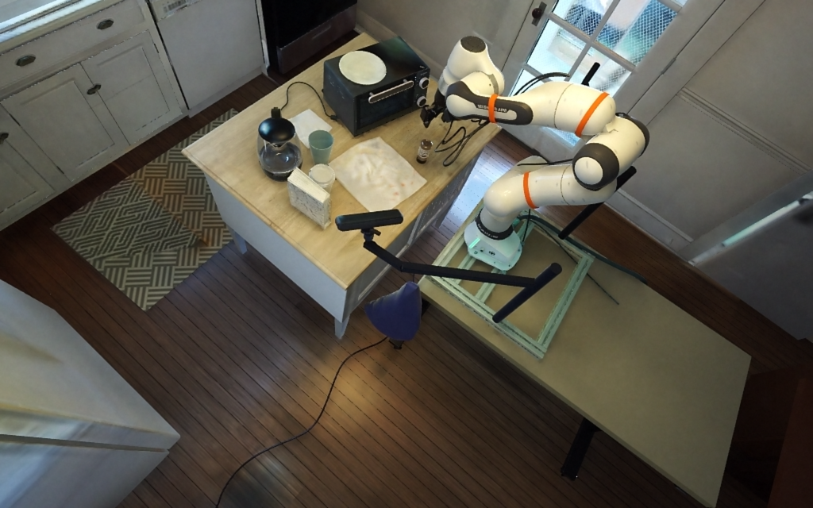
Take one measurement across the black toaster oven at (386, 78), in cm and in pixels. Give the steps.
Actual span ≈ 41.5 cm
Edges: (327, 104), (424, 62)
Span in pixels = √((424 − 327)² + (104 − 62)²) = 106 px
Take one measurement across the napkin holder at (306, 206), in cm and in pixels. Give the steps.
Actual span ≈ 18.2 cm
Edges: (287, 185), (331, 217)
Span in pixels = √((331 − 287)² + (217 − 185)²) = 54 px
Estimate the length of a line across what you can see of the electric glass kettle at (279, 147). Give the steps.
Actual span ≈ 24.4 cm
Edges: (279, 108), (279, 180)
Span in pixels = 180 − 108 = 72 px
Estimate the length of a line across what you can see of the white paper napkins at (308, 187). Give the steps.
Actual span ≈ 17.2 cm
Edges: (293, 170), (328, 210)
Span in pixels = √((328 − 293)² + (210 − 170)²) = 53 px
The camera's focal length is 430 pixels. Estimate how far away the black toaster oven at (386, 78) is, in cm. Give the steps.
Depth = focal length × actual span / span in pixels = 430 × 41.5 / 106 = 168.3 cm
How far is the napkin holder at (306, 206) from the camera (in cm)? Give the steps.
Depth = focal length × actual span / span in pixels = 430 × 18.2 / 54 = 144.9 cm
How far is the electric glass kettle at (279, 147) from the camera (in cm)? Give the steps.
Depth = focal length × actual span / span in pixels = 430 × 24.4 / 72 = 145.7 cm
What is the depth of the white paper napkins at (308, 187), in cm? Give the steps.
Depth = focal length × actual span / span in pixels = 430 × 17.2 / 53 = 139.5 cm
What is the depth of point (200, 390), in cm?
202.6
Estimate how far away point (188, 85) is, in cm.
246.4
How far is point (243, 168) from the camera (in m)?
1.560
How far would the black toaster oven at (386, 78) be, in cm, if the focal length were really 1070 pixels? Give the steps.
Depth = focal length × actual span / span in pixels = 1070 × 41.5 / 106 = 418.9 cm
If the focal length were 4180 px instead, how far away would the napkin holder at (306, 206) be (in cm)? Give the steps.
Depth = focal length × actual span / span in pixels = 4180 × 18.2 / 54 = 1408.8 cm
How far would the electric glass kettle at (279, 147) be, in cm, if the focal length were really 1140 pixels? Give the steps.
Depth = focal length × actual span / span in pixels = 1140 × 24.4 / 72 = 386.3 cm
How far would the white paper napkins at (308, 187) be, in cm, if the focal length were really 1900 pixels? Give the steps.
Depth = focal length × actual span / span in pixels = 1900 × 17.2 / 53 = 616.6 cm
